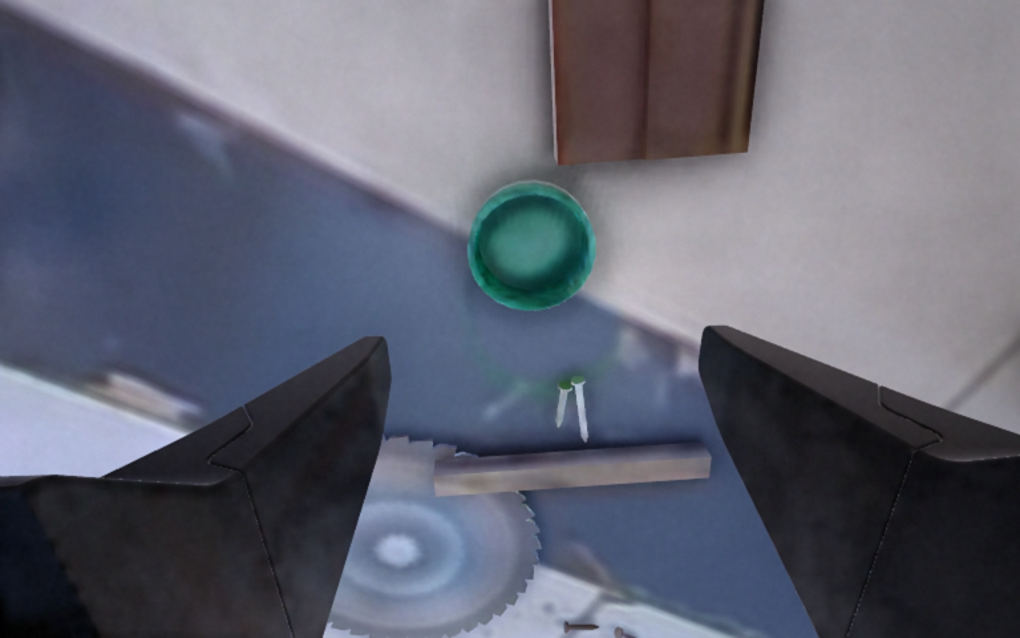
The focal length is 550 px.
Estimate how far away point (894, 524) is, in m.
0.06
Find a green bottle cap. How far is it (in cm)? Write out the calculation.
Position in the image: (554, 237)
Edges: (484, 291), (576, 200)
Size in the image = sqrt((576 - 484)**2 + (291 - 200)**2) = 129 px
Physical size ~ 3.9 cm
Distance = focal length * physical size / size in the image = 550 * 3.9 / 129 = 16.6 cm
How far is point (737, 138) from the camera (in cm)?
14.8
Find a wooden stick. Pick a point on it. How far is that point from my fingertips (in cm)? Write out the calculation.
Where the fingertips would meet: at (544, 356), depth ~ 11.1 cm
Wooden stick: at (527, 465), depth ~ 20.6 cm
Forward = object depth - fingertip depth = 20.6 - 11.1 = 9.5 cm
Right of the fingertips ~ 0.0 cm
Down from the fingertips ~ 4.7 cm
Total distance = sqrt(forward**2 + right**2 + down**2) = sqrt(9.5**2 + 0.0**2 + 4.7**2) = 10.6 cm
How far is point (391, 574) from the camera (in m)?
0.24
